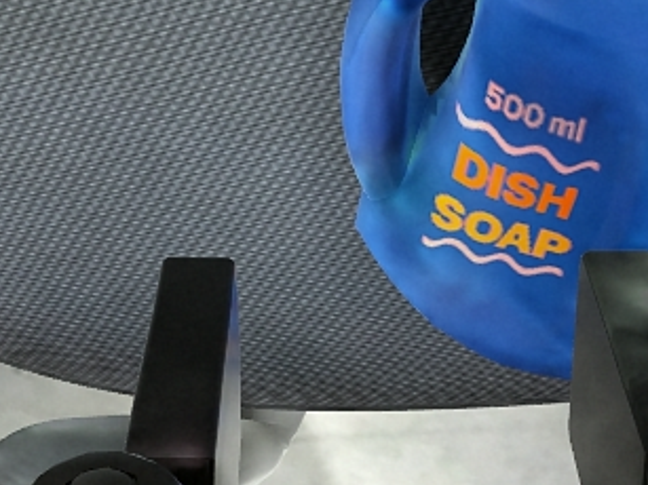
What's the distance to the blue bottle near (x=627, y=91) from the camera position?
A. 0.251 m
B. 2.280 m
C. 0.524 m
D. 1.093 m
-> A.
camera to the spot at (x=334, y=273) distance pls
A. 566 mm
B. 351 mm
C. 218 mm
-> B.
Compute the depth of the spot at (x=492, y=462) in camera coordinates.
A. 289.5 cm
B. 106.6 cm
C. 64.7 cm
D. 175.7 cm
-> B.
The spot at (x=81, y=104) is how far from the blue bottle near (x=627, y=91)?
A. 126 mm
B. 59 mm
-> A.
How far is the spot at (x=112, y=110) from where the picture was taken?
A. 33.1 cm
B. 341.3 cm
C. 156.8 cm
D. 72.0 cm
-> A.
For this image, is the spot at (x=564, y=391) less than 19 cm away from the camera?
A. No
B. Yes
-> A.
